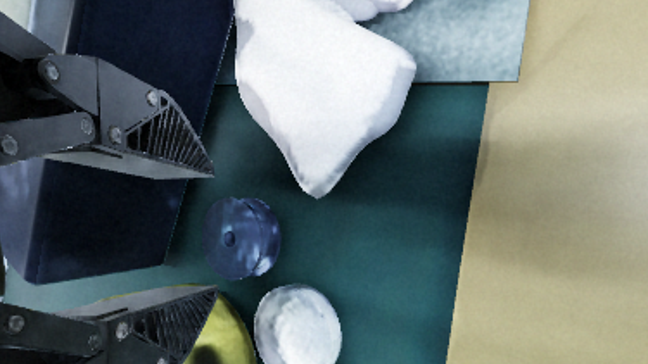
### What is the two-direction offset between the gripper axis and the small white round cap @ (301,338)? Reply in plain English.
4.4 cm right and 4.3 cm down, roughly.

### Does the small dark blue spool @ (242,240) lie on the left-hand or right-hand side of the gripper? Reply in plain English.
My answer: right.

### gripper pushed 5 cm where it points... still short of the small dark blue spool @ (242,240)? (Y/N)
N

### how much do i slide the jaws over and up or down so they're lined up on the spot at (235,271)
Reply in plain English.
Translate 0.9 cm right and 1.4 cm down.

### how much further forward from the jaw tips to the small white round cap @ (301,338)
Reply in plain English.
Roughly 1.6 cm.

### In the direction the gripper is pointing, how far off is the spot at (220,301)? Reply in plain English.
3.9 cm from the fingertips.

### Given the gripper's current pointing direction, how far ahead of the fingertips is the spot at (235,271)? Reply in plain English.
Roughly 2.5 cm ahead of the tips.

